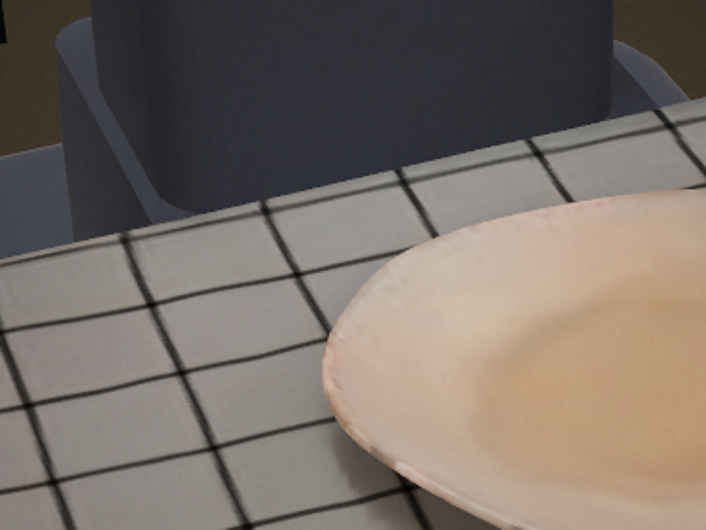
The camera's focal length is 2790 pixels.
Operator: For this image, is the surface at column 330, row 370 less than 0.4 meters away from the camera?
Options: No | Yes
Robot: No
Operator: Give the 3D distance separating the surface at column 330, row 370 and the surface at column 697, row 307.
Options: 0.125 meters | 0.074 meters
Robot: 0.125 meters
Operator: What's the range from the camera to the surface at column 648, row 373?
Options: 1.331 meters | 2.132 meters | 0.831 meters
Robot: 0.831 meters
Operator: Estimate the camera's range to the surface at column 474, row 413.
Options: 0.819 meters | 1.766 meters
Robot: 0.819 meters
Operator: Range to the surface at column 697, row 307?
Options: 1.530 meters | 0.857 meters | 0.480 meters | 2.731 meters
Robot: 0.857 meters
Operator: Give me the range from the camera to the surface at column 582, row 330.
Options: 0.850 meters | 0.587 meters
Robot: 0.850 meters
Operator: Give me the range from the camera to the surface at column 419, row 292.
Options: 0.281 meters | 0.862 meters | 1.509 meters | 0.492 meters
Robot: 0.862 meters
